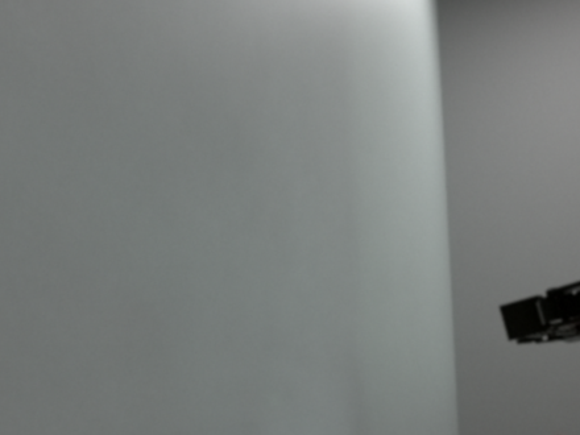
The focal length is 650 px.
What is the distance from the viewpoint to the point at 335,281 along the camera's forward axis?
3.754 feet

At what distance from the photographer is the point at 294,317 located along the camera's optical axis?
34.98 inches

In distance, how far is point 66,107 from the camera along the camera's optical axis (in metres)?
0.446

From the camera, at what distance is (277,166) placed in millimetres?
887

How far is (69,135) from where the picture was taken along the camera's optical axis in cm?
44.4

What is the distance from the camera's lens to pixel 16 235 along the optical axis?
37.7cm

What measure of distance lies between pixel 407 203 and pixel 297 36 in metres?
1.308

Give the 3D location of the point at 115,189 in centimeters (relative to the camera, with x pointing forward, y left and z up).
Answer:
(49.0, 13.1, 1.8)

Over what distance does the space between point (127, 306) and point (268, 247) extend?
348 millimetres

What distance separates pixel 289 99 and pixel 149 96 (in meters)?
0.435

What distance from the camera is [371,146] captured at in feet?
5.368

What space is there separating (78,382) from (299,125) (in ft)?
2.206

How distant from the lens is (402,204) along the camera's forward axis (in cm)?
214.1

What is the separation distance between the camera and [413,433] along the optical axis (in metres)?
1.958

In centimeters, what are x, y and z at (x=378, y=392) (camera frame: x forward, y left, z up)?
(145.4, -20.5, -40.7)

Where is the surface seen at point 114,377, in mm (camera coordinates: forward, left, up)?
(449, 127, -117)

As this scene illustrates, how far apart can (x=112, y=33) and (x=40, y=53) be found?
0.330ft

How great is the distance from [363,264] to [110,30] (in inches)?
38.13
